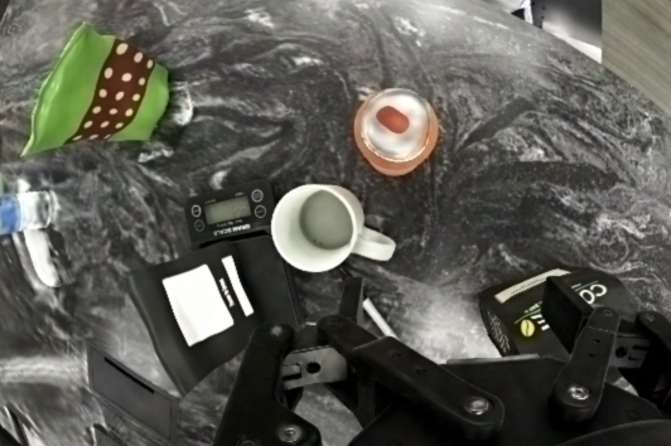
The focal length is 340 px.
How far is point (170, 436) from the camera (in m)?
0.47
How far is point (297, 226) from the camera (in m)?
0.38
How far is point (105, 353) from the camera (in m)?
0.44
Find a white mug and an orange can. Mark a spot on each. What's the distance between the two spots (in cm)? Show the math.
White mug: at (317, 221), depth ≈ 39.6 cm
Orange can: at (409, 121), depth ≈ 23.5 cm
Offset across the image ≈ 11.6 cm
Depth offset = 39.6 − 23.5 = 16.1 cm
Total distance = √(offset across the image² + depth offset²) = √(11.6² + 16.1²) = 19.8 cm
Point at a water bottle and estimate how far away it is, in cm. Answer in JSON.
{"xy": [38, 208], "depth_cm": 37.6}
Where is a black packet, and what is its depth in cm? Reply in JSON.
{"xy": [173, 301], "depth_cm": 28.9}
